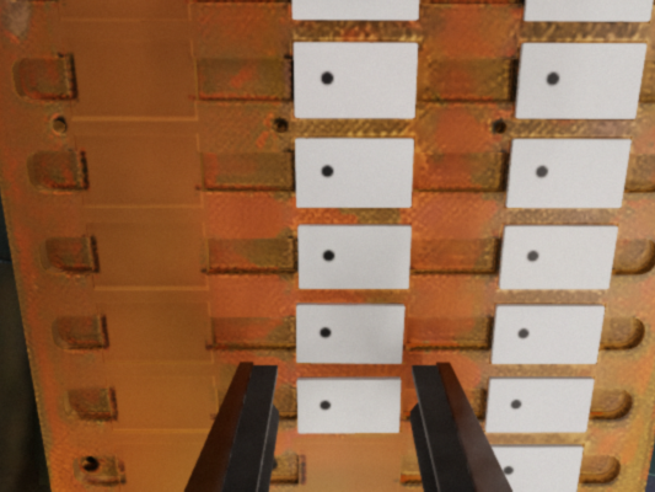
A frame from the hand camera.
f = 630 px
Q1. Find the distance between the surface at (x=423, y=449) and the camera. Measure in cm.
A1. 18 centimeters.

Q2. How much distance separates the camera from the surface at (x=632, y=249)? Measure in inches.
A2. 8 inches.

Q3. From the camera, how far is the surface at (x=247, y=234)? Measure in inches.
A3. 8 inches.

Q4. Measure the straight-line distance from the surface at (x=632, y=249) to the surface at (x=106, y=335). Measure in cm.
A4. 17 centimeters.

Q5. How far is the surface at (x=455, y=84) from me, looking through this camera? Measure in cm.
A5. 18 centimeters.

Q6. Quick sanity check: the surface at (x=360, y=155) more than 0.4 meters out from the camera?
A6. No.

